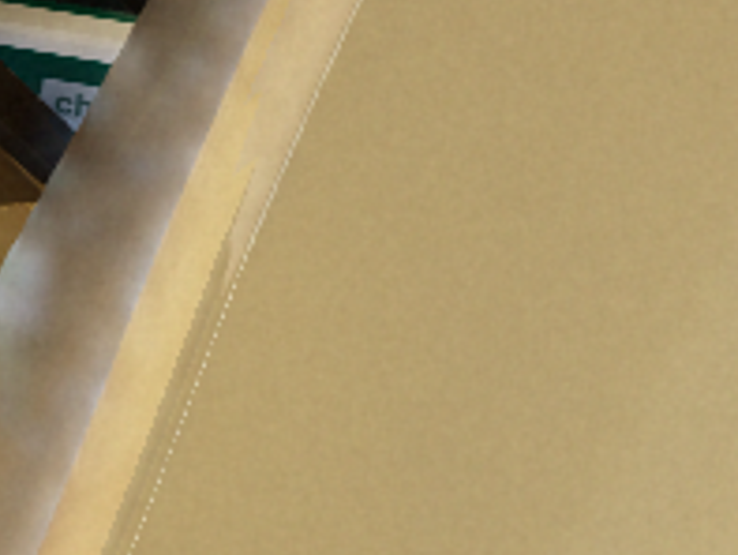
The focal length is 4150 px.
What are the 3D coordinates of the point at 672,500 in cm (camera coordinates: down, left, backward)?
(1.7, -2.3, -32.2)

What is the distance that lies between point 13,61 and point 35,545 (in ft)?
0.683

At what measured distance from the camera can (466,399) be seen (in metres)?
0.276

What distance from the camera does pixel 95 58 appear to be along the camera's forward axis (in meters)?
0.431

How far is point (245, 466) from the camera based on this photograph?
24.3cm

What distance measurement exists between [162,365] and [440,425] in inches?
1.74

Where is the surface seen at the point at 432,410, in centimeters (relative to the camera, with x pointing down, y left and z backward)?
(0.9, -0.4, -27.1)

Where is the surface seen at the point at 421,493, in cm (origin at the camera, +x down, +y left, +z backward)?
(1.4, -0.3, -27.2)

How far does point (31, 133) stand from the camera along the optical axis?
1.404 ft

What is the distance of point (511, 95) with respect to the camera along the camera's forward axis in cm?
27.3

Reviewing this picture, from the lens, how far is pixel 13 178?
0.432m

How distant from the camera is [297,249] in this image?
245mm

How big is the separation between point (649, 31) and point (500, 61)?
2.6 centimetres

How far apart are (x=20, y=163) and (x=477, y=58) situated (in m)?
0.168

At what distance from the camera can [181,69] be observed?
0.337 metres

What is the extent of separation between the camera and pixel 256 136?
23.8cm
